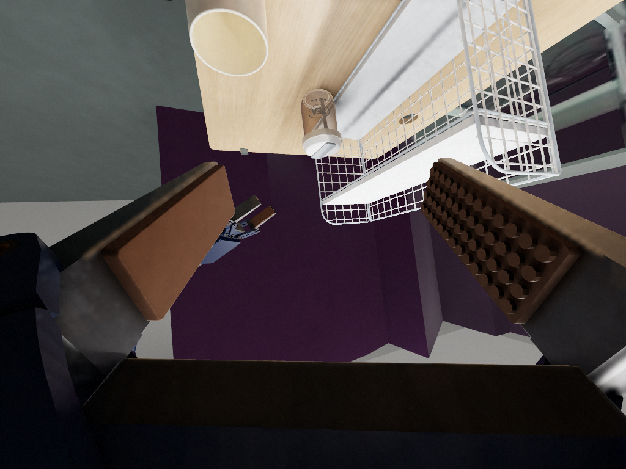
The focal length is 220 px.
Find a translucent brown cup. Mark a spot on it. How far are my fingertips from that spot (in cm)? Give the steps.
Where the fingertips would meet: at (325, 176), depth ≈ 9.9 cm
Translucent brown cup: at (319, 104), depth ≈ 43.4 cm
Ahead = object depth − fingertip depth = 43.4 − 9.9 = 33.5 cm
Right of the fingertips ≈ 0.7 cm
Down from the fingertips ≈ -22.7 cm
Distance = √(ahead² + right² + down²) = √(33.5² + 0.7² + (-22.7)²) = 40.5 cm
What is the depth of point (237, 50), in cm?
27.5
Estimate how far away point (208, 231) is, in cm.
7.1
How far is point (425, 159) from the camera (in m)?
0.319
